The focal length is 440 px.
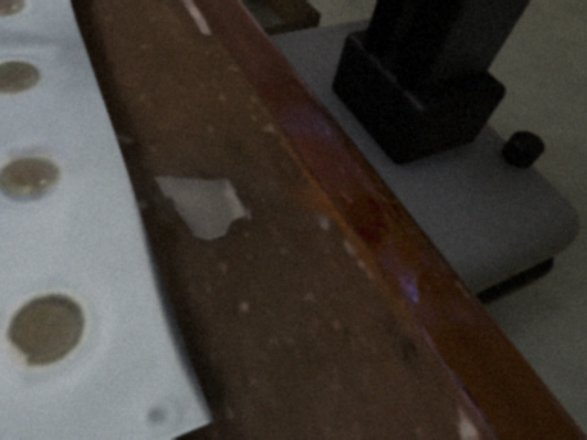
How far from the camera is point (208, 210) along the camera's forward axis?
0.14m

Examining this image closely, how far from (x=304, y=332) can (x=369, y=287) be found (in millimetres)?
25

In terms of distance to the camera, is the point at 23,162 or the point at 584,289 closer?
the point at 23,162

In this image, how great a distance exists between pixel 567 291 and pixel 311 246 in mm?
742

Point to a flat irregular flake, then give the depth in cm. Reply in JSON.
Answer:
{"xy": [197, 197], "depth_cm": 13.9}

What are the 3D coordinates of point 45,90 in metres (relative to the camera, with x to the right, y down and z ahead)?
(-0.075, -0.039, 0.128)

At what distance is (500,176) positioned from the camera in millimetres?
561

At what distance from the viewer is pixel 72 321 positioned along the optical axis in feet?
0.31

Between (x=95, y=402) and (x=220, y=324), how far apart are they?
39 millimetres

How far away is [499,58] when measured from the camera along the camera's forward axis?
3.629 feet

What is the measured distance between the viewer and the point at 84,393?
87mm

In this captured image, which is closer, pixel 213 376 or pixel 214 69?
pixel 213 376

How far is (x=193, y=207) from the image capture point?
13.7 cm

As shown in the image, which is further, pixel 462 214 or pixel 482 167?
pixel 482 167

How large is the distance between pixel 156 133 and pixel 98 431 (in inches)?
4.03

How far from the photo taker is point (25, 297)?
3.69 inches

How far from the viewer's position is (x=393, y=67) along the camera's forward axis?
1.678ft

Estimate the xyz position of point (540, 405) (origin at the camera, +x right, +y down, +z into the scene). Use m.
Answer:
(0.064, 0.049, 0.122)
